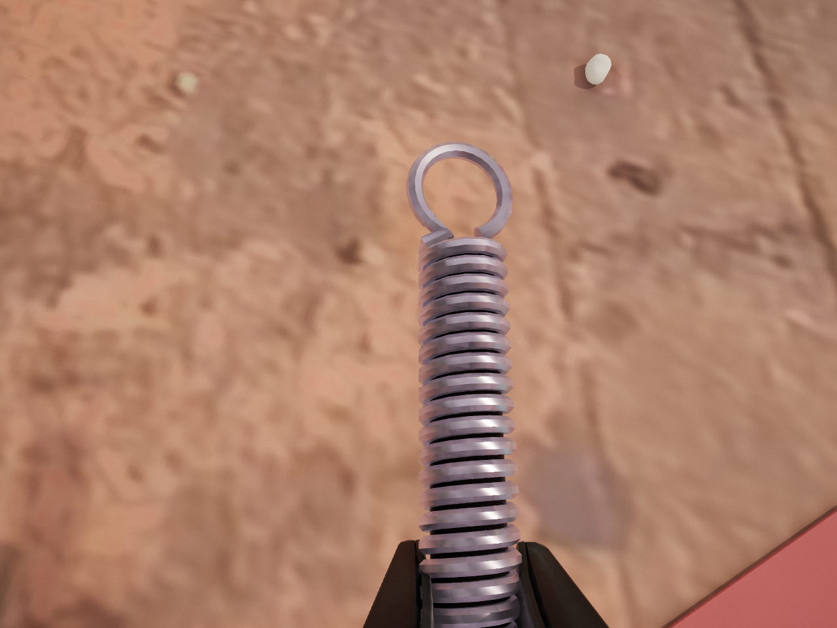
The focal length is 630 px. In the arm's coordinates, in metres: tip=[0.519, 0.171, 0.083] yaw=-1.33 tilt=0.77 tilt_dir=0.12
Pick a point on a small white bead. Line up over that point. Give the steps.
Small white bead: at (601, 65)
Going straight down, the gripper lands at: (404, 549)
Error right in the picture ≈ 0.073 m
Error up in the picture ≈ 0.166 m
Picture right, in the arm's axes = (cos(yaw), sin(yaw)) = (cos(-1.33), sin(-1.33)) = (0.238, -0.971)
Picture up, in the arm's axes = (-sin(yaw), cos(yaw)) = (0.971, 0.238)
Move = error right · picture right + error up · picture up = 0.073 · (0.238, -0.971) + 0.166 · (0.971, 0.238) = (0.179, -0.031) m
Goal = tip + move = (0.519, 0.171) + (0.179, -0.031) = (0.698, 0.140) m
Distance to move = √(0.179² + (-0.031)²) = 0.182 m
Lined up before moving (within 0.02 m)? 0.182 ≥ 0.02, so no
